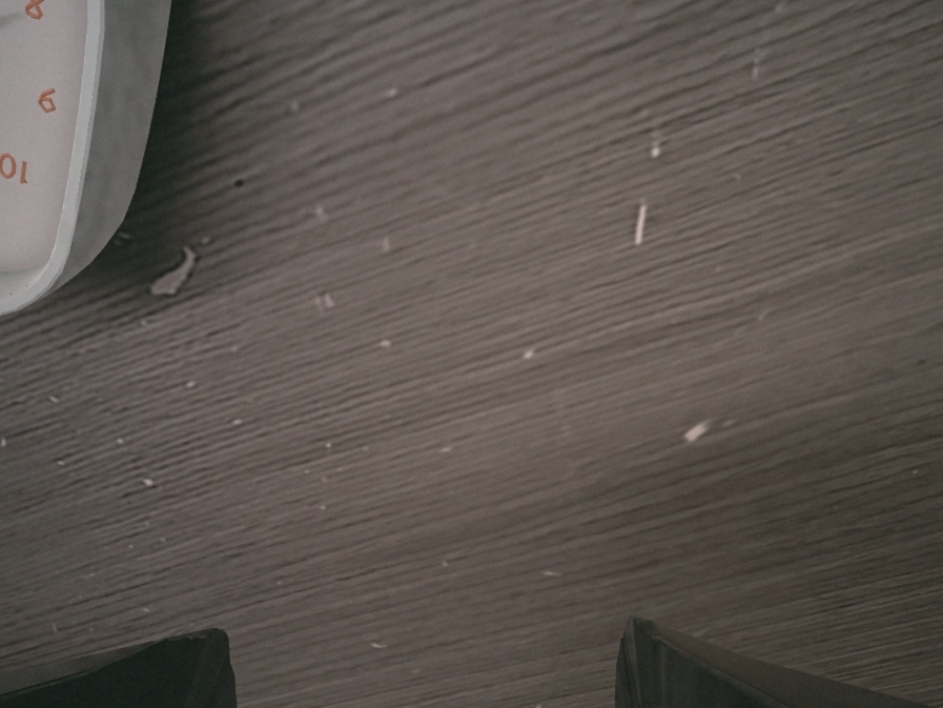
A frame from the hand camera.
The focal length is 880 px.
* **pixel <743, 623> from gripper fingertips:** 16.0 centimetres.
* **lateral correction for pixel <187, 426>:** Left.
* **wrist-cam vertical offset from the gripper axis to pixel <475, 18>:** Up: 9.9 centimetres.
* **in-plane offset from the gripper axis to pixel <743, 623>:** Right: 7.7 centimetres, down: 5.7 centimetres.
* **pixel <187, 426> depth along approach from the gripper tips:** 12.1 centimetres.
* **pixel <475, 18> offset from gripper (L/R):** Right: 0.3 centimetres.
